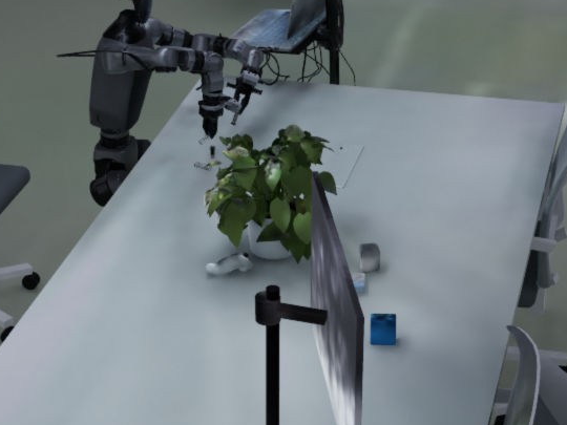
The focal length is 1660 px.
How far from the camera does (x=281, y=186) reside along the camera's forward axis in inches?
174.67

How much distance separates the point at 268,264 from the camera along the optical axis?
4348 millimetres

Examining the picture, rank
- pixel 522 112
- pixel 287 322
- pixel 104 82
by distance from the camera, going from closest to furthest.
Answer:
pixel 287 322
pixel 104 82
pixel 522 112

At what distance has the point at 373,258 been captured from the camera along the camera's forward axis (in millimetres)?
4281

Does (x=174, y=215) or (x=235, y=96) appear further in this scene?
(x=235, y=96)

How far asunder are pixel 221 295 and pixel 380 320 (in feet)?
1.536

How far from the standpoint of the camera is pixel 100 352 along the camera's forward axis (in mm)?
3978

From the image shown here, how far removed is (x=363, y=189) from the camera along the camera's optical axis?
4.735m

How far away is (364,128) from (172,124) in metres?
0.594

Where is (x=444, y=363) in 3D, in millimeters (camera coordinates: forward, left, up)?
(3907, -380, -356)

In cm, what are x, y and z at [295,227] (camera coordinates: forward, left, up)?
(419.1, -3.0, -3.7)

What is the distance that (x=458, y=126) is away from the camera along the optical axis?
511.3 cm

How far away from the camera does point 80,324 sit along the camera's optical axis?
13.426 feet

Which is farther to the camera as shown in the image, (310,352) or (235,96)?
(235,96)

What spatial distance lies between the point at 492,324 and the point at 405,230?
534mm

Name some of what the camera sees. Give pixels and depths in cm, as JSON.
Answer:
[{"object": "green plant", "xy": [282, 228], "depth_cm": 420.6}]

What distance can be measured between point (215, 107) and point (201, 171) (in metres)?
0.218

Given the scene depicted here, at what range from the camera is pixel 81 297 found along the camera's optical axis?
4211mm
